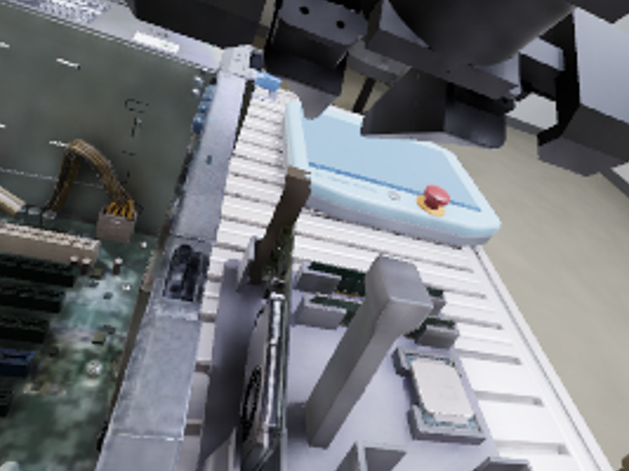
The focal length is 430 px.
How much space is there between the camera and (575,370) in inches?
60.48

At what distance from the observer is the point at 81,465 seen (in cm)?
23.5

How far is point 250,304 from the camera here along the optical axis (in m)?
0.362

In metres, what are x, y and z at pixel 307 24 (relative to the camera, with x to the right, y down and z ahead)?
(-0.002, -0.064, 0.122)

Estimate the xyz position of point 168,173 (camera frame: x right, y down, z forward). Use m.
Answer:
(-0.107, -0.050, 0.324)

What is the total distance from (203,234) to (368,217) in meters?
0.359

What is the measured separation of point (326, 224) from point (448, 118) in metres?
0.334

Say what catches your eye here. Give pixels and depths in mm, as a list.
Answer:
- grey parts holder (361, 465): 260 mm
- silver processor chip (437, 387): 351 mm
- graphics card (269, 422): 228 mm

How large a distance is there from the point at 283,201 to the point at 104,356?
0.465 ft

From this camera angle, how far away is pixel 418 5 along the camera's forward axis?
4.16 inches

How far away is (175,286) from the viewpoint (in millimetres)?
139

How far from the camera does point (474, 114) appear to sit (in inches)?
6.34

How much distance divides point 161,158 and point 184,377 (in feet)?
0.754

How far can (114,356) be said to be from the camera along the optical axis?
27.7 cm

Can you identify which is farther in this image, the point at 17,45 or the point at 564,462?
the point at 564,462

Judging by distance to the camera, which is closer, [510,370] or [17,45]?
[17,45]

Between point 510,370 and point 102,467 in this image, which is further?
point 510,370

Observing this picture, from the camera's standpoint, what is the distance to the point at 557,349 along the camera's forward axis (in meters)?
1.585
